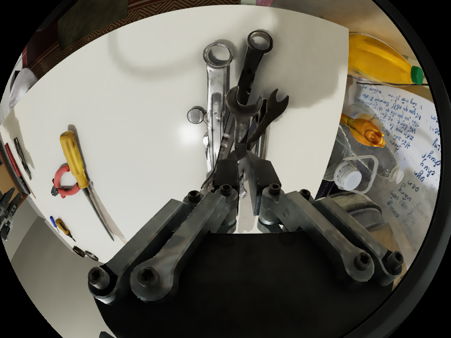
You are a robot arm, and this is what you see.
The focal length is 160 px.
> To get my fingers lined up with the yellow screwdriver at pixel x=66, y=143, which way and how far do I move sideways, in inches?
left 8.8 inches
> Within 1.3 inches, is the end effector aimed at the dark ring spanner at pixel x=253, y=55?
no
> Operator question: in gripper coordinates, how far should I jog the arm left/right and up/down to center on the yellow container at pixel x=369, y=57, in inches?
right 11.2 inches, up 6.6 inches
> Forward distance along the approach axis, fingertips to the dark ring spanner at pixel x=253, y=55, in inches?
0.4 inches
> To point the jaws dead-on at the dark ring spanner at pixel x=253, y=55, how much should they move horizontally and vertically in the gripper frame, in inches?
right 0.4 inches, up 3.1 inches
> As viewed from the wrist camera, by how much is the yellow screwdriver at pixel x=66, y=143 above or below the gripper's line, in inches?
up 0.6 inches
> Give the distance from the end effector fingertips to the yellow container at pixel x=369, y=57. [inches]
14.4 inches
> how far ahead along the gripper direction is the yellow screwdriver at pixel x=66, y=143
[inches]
0.3 inches
